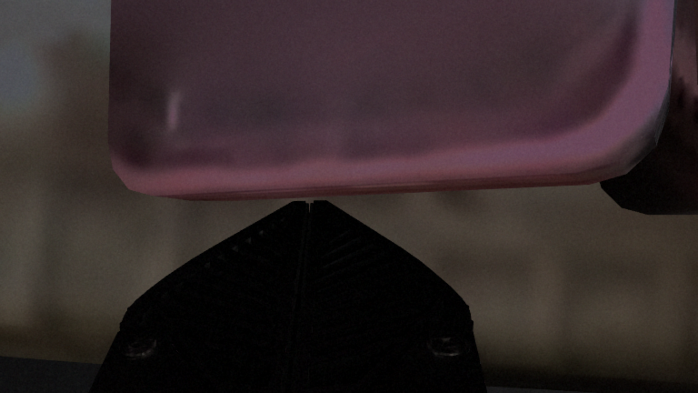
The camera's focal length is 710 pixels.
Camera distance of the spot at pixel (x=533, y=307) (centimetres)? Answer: 15.8 cm
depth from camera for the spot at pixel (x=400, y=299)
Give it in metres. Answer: 0.108 m
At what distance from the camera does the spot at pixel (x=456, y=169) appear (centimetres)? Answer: 11.5 cm
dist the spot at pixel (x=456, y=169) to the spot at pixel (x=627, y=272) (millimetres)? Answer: 65 mm
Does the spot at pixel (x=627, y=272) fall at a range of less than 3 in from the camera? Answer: no
